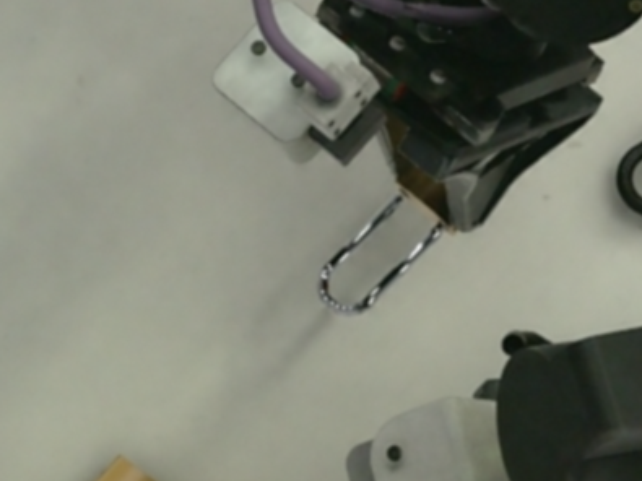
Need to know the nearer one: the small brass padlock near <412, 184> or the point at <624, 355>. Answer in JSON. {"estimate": "point at <624, 355>"}
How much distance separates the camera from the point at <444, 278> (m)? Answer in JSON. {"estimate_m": 1.90}
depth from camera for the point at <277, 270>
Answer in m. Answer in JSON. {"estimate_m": 1.91}
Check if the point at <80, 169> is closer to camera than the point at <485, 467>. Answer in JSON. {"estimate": false}
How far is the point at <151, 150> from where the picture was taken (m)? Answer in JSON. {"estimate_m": 1.92}
